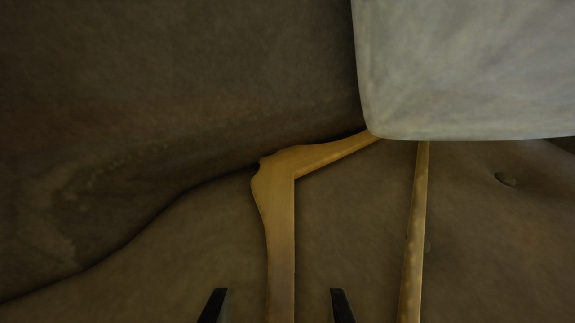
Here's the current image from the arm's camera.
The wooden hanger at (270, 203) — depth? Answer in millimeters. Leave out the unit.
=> 150
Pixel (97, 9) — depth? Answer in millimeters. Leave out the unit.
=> 85
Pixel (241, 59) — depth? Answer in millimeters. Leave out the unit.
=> 119
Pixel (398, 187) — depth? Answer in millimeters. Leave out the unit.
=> 190
